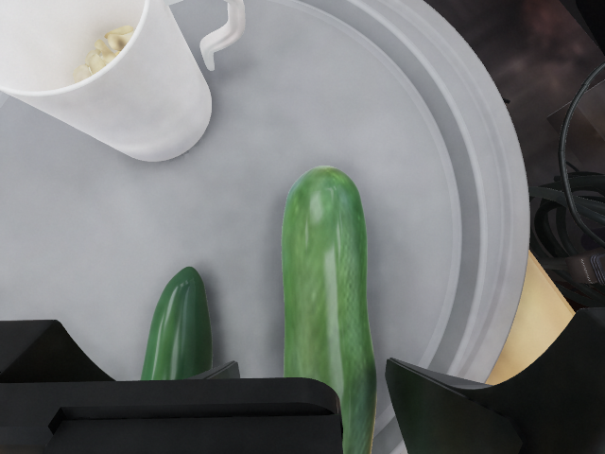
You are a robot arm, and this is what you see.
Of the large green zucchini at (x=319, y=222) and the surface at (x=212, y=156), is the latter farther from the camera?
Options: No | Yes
Yes
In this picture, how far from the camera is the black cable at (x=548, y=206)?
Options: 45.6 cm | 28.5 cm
28.5 cm
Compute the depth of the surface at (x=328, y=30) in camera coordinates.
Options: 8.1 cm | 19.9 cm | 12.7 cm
19.9 cm
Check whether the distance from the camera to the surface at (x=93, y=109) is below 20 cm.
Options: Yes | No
Yes
